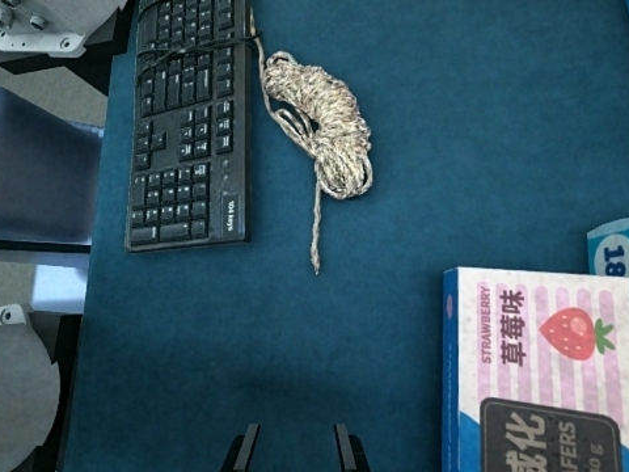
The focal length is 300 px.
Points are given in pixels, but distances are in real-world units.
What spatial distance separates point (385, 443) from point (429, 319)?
0.339ft

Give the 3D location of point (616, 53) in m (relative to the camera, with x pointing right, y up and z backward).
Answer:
(0.250, 0.151, -0.254)

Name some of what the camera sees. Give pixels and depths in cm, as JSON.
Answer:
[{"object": "black keyboard", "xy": [195, 70], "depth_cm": 32.1}, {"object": "beige rope hank", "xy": [345, 175], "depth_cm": 25.5}]

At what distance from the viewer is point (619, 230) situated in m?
0.203

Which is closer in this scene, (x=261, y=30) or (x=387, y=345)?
(x=387, y=345)

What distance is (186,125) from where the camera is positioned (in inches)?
12.21

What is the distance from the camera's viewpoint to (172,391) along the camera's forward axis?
0.282 m

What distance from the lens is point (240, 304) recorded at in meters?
0.283

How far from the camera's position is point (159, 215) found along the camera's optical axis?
29.8 centimetres

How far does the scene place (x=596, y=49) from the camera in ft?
0.845

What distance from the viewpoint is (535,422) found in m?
0.178

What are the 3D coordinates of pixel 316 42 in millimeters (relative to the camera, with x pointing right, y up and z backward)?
(2, 207, -320)

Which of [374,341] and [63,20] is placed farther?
[63,20]

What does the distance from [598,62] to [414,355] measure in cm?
28.9

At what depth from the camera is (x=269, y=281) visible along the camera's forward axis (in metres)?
0.282

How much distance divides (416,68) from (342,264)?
0.660 feet

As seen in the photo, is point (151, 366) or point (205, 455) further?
point (151, 366)

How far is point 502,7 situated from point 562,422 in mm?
340
